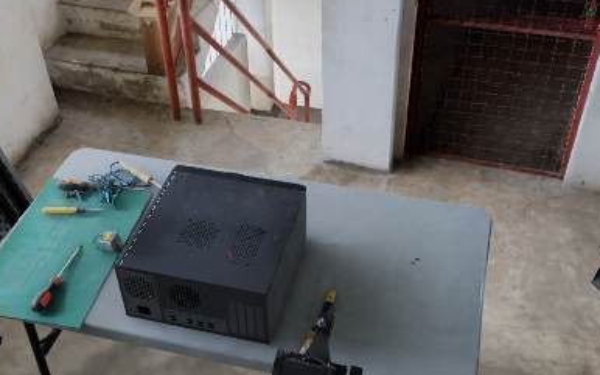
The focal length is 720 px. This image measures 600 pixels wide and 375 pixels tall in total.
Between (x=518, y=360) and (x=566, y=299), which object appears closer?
(x=518, y=360)

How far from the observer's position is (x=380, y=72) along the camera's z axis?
282.2cm

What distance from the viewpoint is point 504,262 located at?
2762 mm

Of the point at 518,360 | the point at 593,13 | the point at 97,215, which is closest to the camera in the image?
the point at 97,215

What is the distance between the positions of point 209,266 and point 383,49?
147.2 cm

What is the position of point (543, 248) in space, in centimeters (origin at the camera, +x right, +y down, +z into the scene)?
(95.0, 23.6, 281.2)

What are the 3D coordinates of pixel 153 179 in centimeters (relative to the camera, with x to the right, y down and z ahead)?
(-41.6, -2.2, 205.3)

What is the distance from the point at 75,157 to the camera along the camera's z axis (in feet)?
6.992

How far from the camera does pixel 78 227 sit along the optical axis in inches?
74.99

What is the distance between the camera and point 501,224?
2.911 metres

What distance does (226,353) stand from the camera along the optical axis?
1607 mm

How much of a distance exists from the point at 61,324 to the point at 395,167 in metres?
1.844

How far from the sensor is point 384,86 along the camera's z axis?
2856mm

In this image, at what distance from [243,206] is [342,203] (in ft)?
1.187

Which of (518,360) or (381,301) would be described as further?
(518,360)

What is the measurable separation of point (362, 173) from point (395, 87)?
44.3cm

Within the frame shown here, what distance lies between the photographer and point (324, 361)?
1174 millimetres
